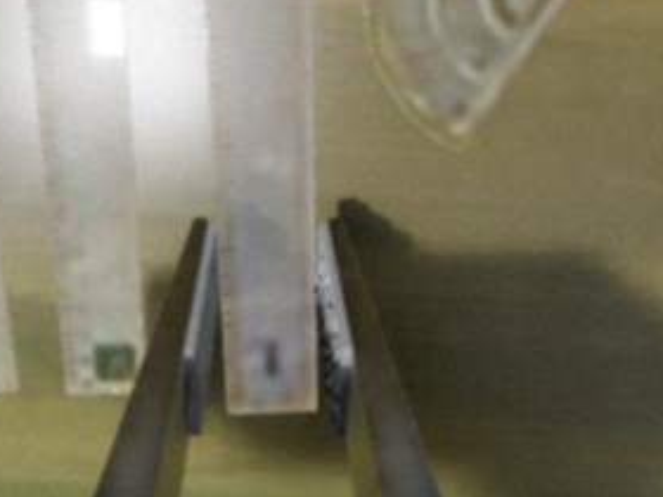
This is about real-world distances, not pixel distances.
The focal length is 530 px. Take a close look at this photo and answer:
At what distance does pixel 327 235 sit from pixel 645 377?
0.469 ft

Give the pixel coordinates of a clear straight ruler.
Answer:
(81, 36)

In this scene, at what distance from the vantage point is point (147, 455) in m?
0.08

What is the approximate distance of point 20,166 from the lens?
0.16 m

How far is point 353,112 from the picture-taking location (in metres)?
0.16

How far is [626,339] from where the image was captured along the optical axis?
0.21m

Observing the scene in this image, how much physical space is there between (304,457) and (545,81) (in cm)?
15.7

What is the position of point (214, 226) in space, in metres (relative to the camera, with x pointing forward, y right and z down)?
(0.141, -0.033, -0.007)

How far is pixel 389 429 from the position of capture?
0.300 feet

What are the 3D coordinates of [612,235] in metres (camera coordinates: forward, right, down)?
(0.192, 0.091, -0.007)

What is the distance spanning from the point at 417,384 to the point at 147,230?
0.11m

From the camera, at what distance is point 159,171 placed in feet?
0.53

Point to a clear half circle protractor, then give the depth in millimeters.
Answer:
(429,22), 154 millimeters

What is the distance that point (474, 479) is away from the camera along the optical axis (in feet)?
0.73

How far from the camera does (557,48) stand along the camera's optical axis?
16.5 cm

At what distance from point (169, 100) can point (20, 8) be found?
0.05 metres
